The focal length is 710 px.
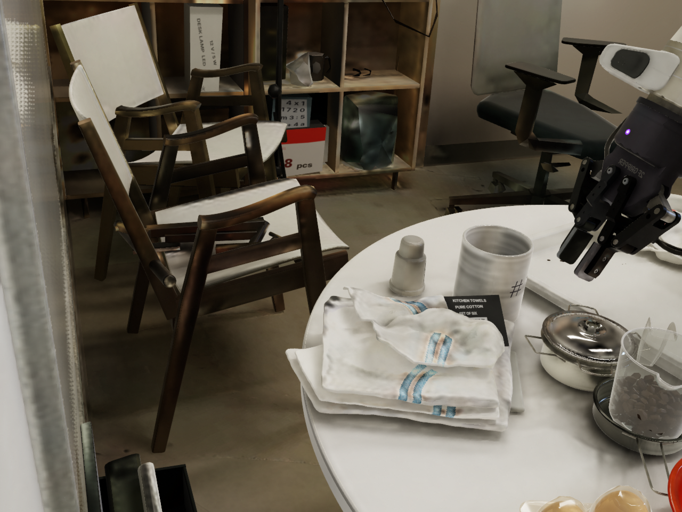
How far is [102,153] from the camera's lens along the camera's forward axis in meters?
1.30

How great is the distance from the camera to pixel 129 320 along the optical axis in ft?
6.64

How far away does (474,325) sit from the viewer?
0.72 m

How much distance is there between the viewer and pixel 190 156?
7.356 feet

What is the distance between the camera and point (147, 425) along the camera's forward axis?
1721 millimetres

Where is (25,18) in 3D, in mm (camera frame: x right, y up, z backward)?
(-327, 247, -740)

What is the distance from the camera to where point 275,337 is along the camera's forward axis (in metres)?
2.08

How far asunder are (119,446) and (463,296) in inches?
45.65

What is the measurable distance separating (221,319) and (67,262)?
939 mm

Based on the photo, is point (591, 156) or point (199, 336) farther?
point (591, 156)

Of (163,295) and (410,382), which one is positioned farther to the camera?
(163,295)

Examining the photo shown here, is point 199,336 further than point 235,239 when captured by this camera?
Yes

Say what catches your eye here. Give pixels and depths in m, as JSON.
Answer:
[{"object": "metal pot", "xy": [561, 351], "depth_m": 0.738}, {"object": "shaker", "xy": [401, 285], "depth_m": 0.878}, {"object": "shallow round metal container", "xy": [640, 442], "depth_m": 0.655}, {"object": "pot lid", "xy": [579, 333], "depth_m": 0.740}, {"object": "white folded cloths", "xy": [417, 335], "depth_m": 0.697}]

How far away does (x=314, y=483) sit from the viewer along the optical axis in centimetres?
158.9

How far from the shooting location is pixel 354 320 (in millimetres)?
740

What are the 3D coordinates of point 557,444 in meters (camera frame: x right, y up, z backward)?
(0.203, -0.176, -0.667)

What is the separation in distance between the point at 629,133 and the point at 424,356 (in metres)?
0.28

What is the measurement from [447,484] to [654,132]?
1.193ft
